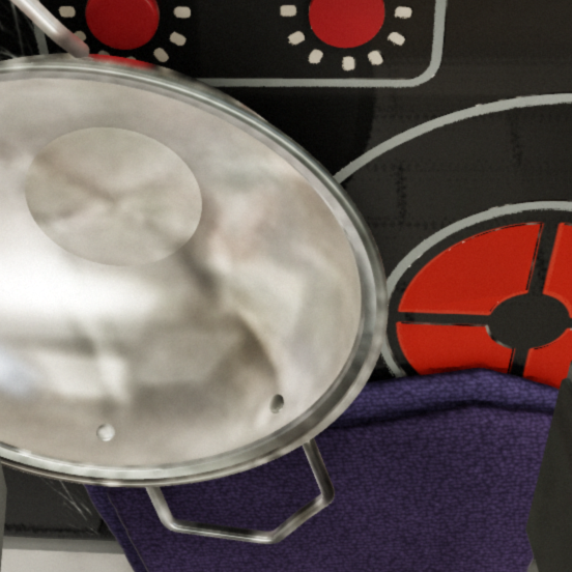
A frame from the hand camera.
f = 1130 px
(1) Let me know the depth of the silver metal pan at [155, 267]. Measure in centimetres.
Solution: 22.0 centimetres
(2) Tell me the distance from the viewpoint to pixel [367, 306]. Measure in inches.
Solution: 7.3 inches
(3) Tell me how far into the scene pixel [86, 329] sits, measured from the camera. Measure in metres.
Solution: 0.225 metres
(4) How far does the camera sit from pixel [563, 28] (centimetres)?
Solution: 18.5 centimetres
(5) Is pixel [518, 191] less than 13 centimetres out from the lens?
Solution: no
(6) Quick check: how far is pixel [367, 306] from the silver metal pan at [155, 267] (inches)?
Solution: 2.0 inches
